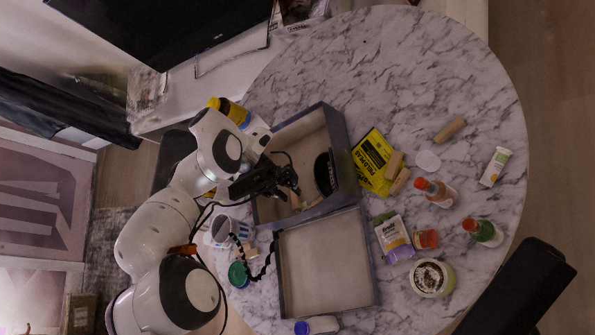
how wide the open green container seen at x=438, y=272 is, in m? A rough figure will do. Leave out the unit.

0.10

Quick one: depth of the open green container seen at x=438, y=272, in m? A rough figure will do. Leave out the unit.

0.94

